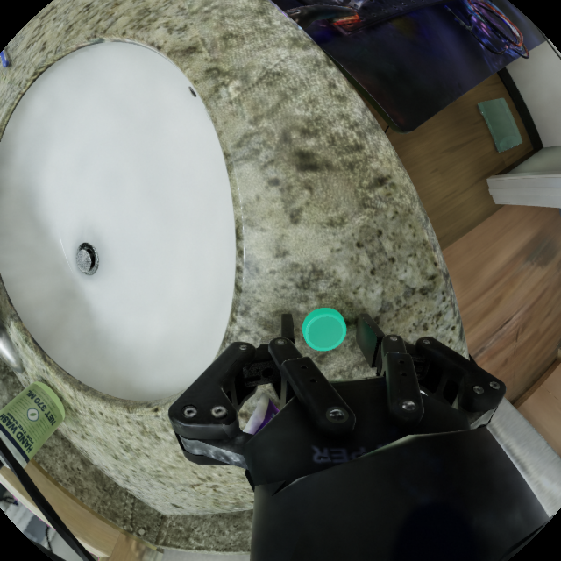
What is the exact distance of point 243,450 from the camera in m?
0.07

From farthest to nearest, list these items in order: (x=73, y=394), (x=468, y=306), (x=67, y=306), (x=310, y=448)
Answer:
(x=468, y=306)
(x=67, y=306)
(x=73, y=394)
(x=310, y=448)

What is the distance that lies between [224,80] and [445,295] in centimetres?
23.2

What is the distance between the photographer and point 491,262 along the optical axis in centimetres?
102.3

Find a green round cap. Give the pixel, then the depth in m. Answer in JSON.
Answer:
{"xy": [322, 324], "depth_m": 0.165}

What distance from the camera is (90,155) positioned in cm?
25.9

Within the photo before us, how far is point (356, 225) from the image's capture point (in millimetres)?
157

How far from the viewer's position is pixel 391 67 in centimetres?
21.4

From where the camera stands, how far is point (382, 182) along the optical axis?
149 millimetres

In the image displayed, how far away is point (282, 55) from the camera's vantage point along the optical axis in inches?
4.93

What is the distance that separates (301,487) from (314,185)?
0.15 metres

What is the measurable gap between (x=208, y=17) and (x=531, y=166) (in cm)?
143.8

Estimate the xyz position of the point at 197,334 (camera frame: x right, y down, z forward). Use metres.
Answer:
(-0.093, 0.060, 0.264)

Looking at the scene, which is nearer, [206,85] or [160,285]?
[206,85]

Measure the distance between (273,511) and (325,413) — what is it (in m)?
0.04

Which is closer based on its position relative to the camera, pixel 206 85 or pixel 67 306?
pixel 206 85

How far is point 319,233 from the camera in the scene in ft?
0.52

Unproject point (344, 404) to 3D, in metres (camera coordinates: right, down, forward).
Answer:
(0.021, 0.040, 0.072)
